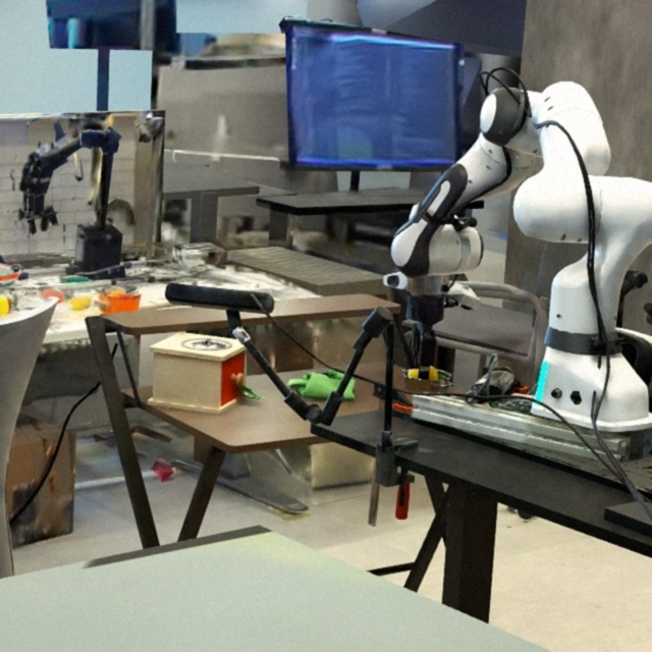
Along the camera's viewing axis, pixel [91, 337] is 13 feet out.
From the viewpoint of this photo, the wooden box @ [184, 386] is 12 feet away.
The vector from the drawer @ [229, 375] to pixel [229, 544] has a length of 3 feet.
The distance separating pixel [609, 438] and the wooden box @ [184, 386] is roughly 3 feet.
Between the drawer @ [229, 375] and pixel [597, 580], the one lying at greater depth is pixel [597, 580].
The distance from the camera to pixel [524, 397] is 10 feet.
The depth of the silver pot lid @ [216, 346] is 12 feet.
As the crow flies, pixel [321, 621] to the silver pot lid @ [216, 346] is 4 feet.
